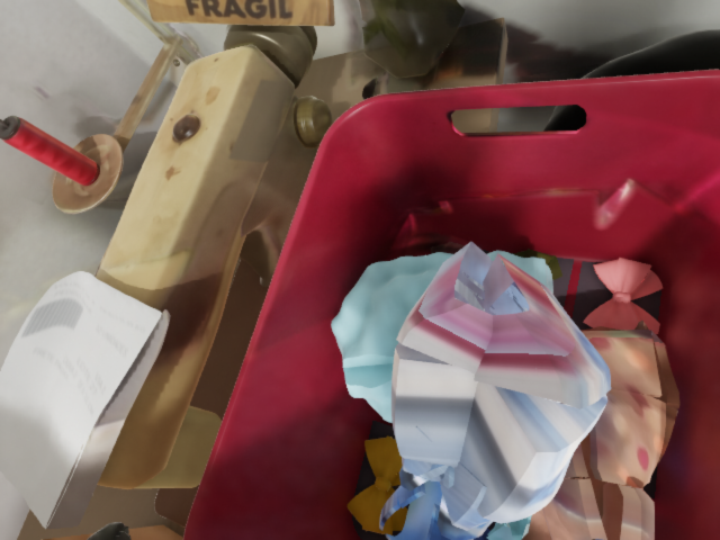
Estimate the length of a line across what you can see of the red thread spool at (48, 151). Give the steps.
Physical size ≈ 3.5 cm
Endpoints: (42, 163), (56, 138)
Apparent size = √((56 - 42)² + (163 - 138)²) = 29 px
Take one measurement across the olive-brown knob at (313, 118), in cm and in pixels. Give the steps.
Physical size ≈ 4.9 cm
Endpoints: (313, 96), (313, 148)
Apparent size = 148 - 96 = 52 px
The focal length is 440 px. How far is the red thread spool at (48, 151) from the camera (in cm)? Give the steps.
Distance = focal length · physical size / apparent size = 440 · 3.5 / 29 = 53.1 cm
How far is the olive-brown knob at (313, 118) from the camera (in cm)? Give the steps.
Distance = focal length · physical size / apparent size = 440 · 4.9 / 52 = 41.5 cm
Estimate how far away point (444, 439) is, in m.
0.241
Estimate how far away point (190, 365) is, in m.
0.341
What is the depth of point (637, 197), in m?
0.327
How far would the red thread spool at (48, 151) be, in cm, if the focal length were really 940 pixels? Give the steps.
Distance = focal length · physical size / apparent size = 940 · 3.5 / 29 = 113.4 cm
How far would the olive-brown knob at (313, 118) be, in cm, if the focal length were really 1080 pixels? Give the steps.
Distance = focal length · physical size / apparent size = 1080 · 4.9 / 52 = 101.8 cm
